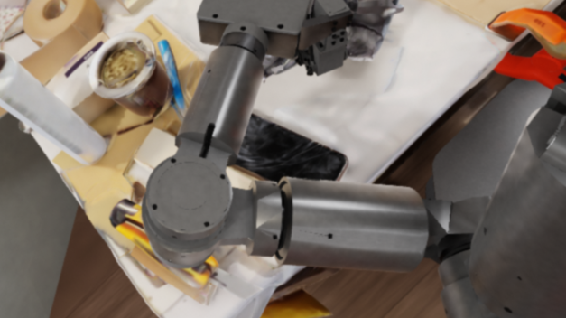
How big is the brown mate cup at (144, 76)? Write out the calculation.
True size ~ 11.4 cm
Opposite edges: (96, 51), (173, 91)
Size in pixels = sqrt((173 - 96)**2 + (91 - 51)**2) = 87 px
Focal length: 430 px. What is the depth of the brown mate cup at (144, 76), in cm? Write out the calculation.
Distance from the camera = focal length * true size / size in pixels = 430 * 11.4 / 87 = 56.3 cm
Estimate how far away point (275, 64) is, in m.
0.510
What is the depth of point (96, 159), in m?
0.626
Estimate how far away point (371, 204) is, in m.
0.333
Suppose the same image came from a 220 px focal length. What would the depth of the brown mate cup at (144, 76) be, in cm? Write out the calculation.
Distance from the camera = focal length * true size / size in pixels = 220 * 11.4 / 87 = 28.8 cm
